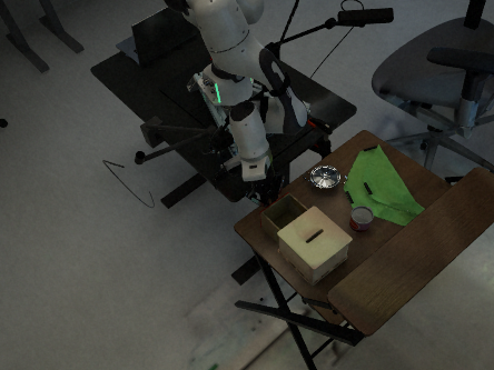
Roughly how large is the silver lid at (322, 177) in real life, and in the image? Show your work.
True size ~ 9.6 cm
Edge pixels: (310, 177), (340, 177)
Size in the image = 340 - 310 = 30 px
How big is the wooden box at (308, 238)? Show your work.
True size ~ 26.6 cm
Edge pixels: (272, 202), (336, 266)
Size in the image = sqrt((336 - 272)**2 + (266 - 202)**2) = 91 px
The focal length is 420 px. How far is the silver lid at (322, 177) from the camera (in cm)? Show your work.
Distance from the camera = focal length * true size / size in the image = 420 * 9.6 / 30 = 134.4 cm
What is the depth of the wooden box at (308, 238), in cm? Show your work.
Distance from the camera = focal length * true size / size in the image = 420 * 26.6 / 91 = 122.8 cm
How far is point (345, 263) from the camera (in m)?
1.239
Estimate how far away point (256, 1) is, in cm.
120.4
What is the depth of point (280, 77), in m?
1.041
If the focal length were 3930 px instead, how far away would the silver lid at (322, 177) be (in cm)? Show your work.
Distance from the camera = focal length * true size / size in the image = 3930 * 9.6 / 30 = 1257.6 cm
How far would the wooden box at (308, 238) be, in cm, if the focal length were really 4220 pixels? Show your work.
Distance from the camera = focal length * true size / size in the image = 4220 * 26.6 / 91 = 1233.5 cm
